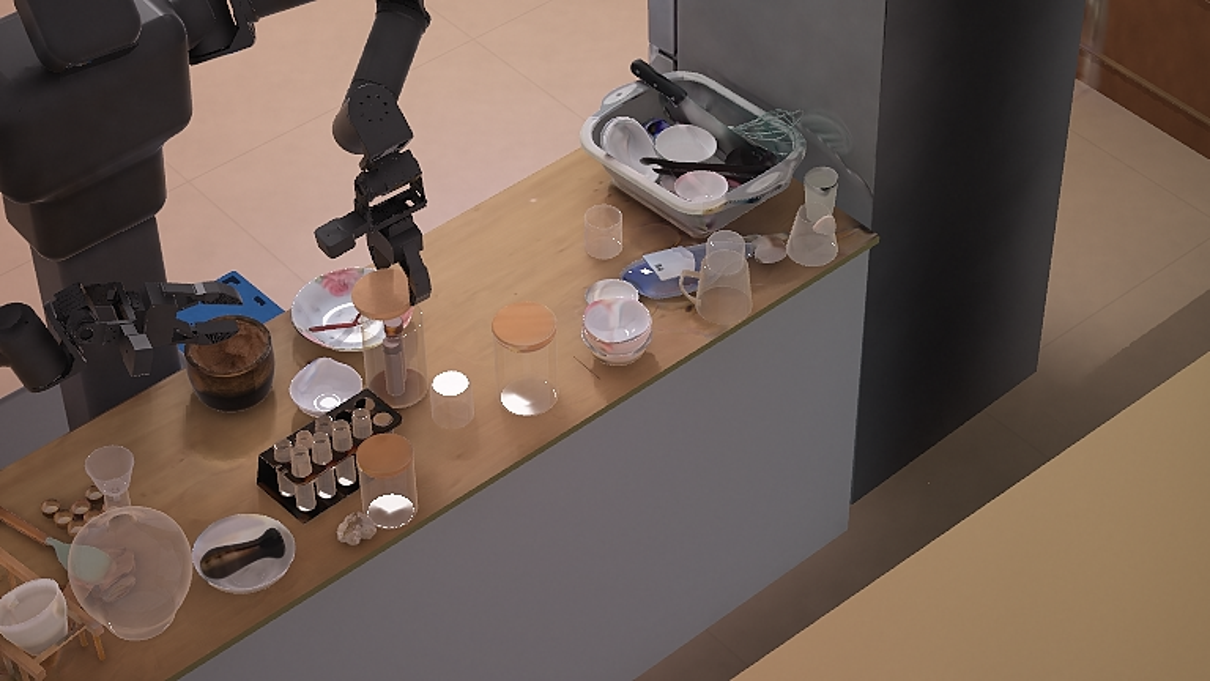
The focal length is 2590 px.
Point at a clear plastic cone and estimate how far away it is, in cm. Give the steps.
Location: (107, 472)
Opposite edges: (109, 446), (109, 496)
Size in the image = 496 - 446 = 50 px
Physical size ~ 7.2 cm
Distance = focal length * physical size / size in the image = 2590 * 7.2 / 50 = 373.0 cm
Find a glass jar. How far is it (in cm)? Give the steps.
Location: (528, 369)
Opposite edges: (494, 376), (557, 374)
Size in the image = sqrt((557 - 494)**2 + (376 - 374)**2) = 63 px
Physical size ~ 9.8 cm
Distance = focal length * physical size / size in the image = 2590 * 9.8 / 63 = 402.9 cm
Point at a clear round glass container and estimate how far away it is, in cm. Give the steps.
Location: (115, 584)
Opposite edges: (78, 532), (182, 602)
Size in the image = sqrt((182 - 78)**2 + (602 - 532)**2) = 125 px
Physical size ~ 18.0 cm
Distance = focal length * physical size / size in the image = 2590 * 18.0 / 125 = 373.0 cm
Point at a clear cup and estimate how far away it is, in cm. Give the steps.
Location: (454, 412)
Opposite edges: (452, 370), (452, 428)
Size in the image = 428 - 370 = 58 px
Physical size ~ 9.1 cm
Distance = focal length * physical size / size in the image = 2590 * 9.1 / 58 = 406.4 cm
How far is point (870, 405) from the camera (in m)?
4.789
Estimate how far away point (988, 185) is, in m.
4.679
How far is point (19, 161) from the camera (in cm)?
378.3
